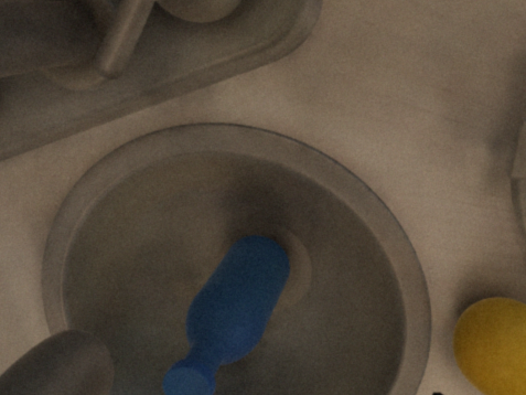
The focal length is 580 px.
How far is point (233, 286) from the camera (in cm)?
23.1
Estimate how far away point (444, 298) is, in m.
0.217
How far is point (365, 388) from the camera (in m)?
0.255
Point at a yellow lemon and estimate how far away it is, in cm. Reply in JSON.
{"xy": [505, 340], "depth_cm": 18.6}
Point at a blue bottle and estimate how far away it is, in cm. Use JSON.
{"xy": [237, 292], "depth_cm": 22.8}
